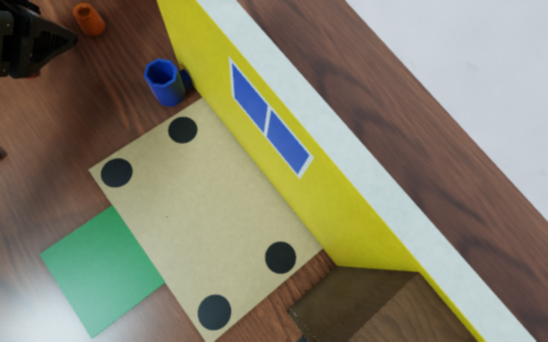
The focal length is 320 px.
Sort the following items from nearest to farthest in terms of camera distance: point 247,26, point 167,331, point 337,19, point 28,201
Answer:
point 247,26 → point 167,331 → point 28,201 → point 337,19

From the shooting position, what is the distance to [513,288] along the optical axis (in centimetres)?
37.7

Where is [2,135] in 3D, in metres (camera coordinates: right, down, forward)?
(-0.324, -0.042, 0.376)

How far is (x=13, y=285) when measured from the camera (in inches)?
13.18

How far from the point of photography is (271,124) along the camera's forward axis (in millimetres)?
250

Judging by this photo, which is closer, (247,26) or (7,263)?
(247,26)

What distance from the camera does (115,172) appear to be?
14.65 inches

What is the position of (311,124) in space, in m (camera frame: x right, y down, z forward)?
(0.024, -0.030, 0.204)

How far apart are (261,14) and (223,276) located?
0.360 metres

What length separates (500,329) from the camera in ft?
0.588

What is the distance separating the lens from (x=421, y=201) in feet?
1.302

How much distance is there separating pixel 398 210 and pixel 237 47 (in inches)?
5.90

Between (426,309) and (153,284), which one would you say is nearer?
(426,309)

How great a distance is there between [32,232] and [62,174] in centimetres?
6.9

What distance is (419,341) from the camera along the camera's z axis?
0.595 ft

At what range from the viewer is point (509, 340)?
7.01 inches

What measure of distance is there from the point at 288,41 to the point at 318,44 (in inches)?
1.64
